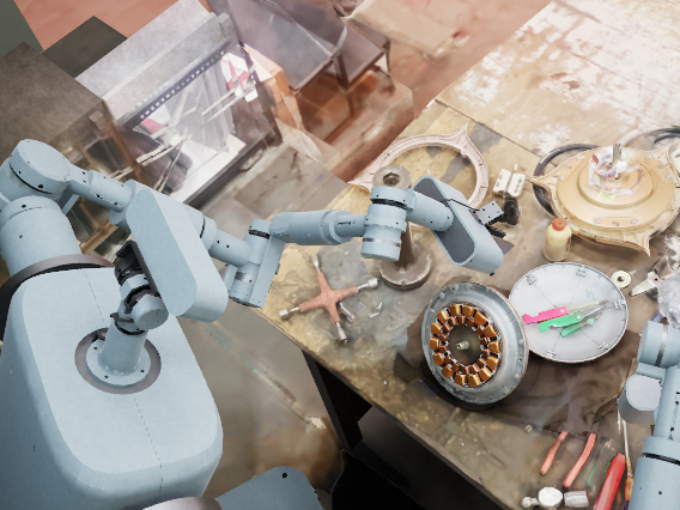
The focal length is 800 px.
The gold stepped round housing at (614, 207) closer than 90 centimeters to the lens?
no
Depth estimate for point (479, 222), please. Use a full sentence.
Point (479, 222) lies at roughly 119 centimeters from the camera.
depth from camera for the pink folding knife at (564, 310)
Use a full sentence.
The camera is separated from the pink folding knife at (564, 310) by 140 centimeters.
Tell me how far into the scene the grey round cover at (536, 299) sits, measured from the camera. Use a full sentence.
The grey round cover at (536, 299) is at a depth of 143 centimeters.
